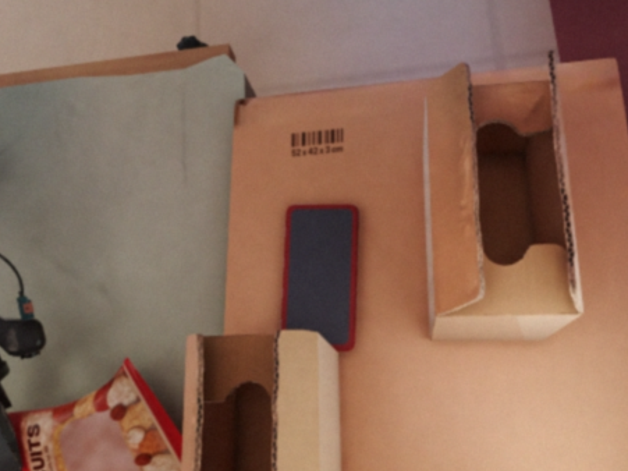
How long would a straight line from the brown cardboard box seen at (x=241, y=393) to the phone seen at (x=333, y=264) be, in centimeters? Format: JSON
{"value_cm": 16.6}
Tell me the distance between the camera and the phone seen at (x=333, y=264). Use centimeters. Format: JSON
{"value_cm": 63.1}
How far does the point at (x=369, y=126) lie from the point of view of this shot, in centimeters? Format: JSON
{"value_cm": 68.4}
Looking at this photo, what's the depth of the point at (x=574, y=85), in centimeters? Format: JSON
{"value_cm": 66.0}
What is the direct line distance between the open brown box seen at (x=492, y=160) and the point at (x=56, y=255), in centimeters? Format: JSON
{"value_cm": 53.0}
